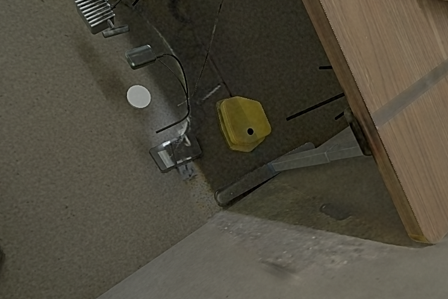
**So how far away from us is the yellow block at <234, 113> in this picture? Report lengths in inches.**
Somewhere near 46 in.

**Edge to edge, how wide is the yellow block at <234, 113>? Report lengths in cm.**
Maybe 24 cm.

